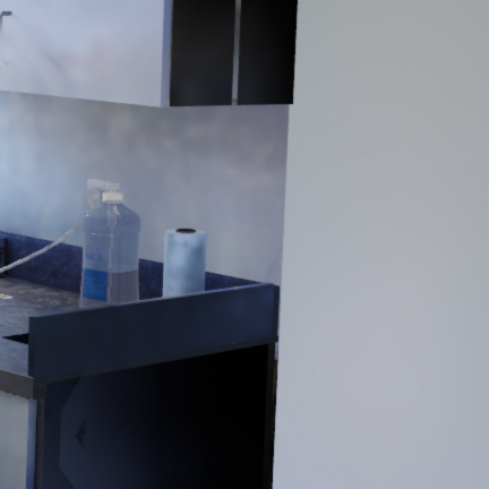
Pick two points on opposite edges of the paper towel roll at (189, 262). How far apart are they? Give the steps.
Real span ≈ 8.1 cm
Edge pixels: (164, 262), (205, 263)
Span in pixels = √((205 − 164)² + (263 − 262)²) = 41 px
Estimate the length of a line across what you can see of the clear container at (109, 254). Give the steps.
Real span ≈ 11.6 cm
Edge pixels: (82, 254), (139, 256)
Span in pixels = √((139 − 82)² + (256 − 254)²) = 57 px
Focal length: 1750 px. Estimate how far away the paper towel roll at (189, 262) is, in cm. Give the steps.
Distance = focal length × real span / span in pixels = 1750 × 8.1 / 41 = 345.7 cm
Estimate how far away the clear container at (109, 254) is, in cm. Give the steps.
Distance = focal length × real span / span in pixels = 1750 × 11.6 / 57 = 356.1 cm
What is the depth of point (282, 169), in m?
3.37
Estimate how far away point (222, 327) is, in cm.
329.2
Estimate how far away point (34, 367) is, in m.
2.98
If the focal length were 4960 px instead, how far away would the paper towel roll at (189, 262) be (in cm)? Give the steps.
Distance = focal length × real span / span in pixels = 4960 × 8.1 / 41 = 979.9 cm
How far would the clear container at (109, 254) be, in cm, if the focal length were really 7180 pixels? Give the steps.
Distance = focal length × real span / span in pixels = 7180 × 11.6 / 57 = 1461.2 cm
